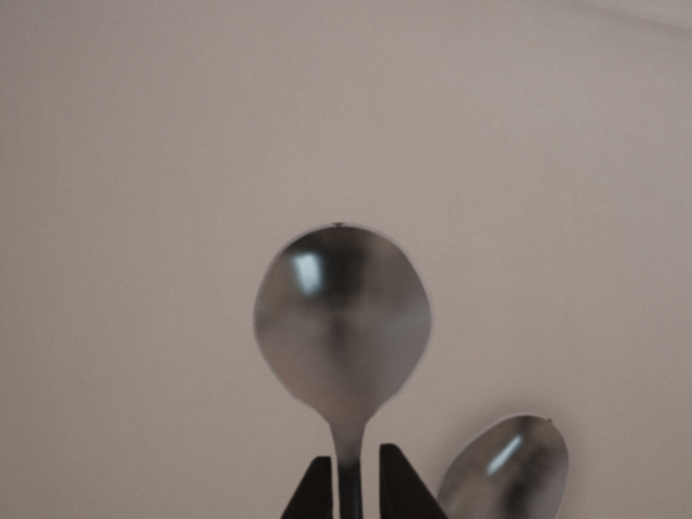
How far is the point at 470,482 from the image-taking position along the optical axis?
20.0 centimetres

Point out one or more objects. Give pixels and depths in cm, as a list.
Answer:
- small silver spoon (320, 294): 11.1 cm

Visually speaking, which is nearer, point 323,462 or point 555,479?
point 323,462

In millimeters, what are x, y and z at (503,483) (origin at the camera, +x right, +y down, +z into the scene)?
(53, 75, 201)

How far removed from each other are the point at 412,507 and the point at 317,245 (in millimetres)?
47

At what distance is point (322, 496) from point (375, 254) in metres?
0.04

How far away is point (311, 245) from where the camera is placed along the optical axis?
10.8cm

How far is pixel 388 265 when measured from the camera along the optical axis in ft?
0.35

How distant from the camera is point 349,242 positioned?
0.11 meters

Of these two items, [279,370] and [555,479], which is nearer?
[279,370]

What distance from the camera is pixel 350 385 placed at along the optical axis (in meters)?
0.11

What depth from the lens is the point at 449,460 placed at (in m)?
0.20

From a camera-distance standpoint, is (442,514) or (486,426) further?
(486,426)

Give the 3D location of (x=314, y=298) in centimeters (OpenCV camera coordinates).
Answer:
(-0.6, 0.7, 11.1)

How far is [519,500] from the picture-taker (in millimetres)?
199

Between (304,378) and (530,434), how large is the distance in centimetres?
11.8

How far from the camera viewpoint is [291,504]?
0.09m
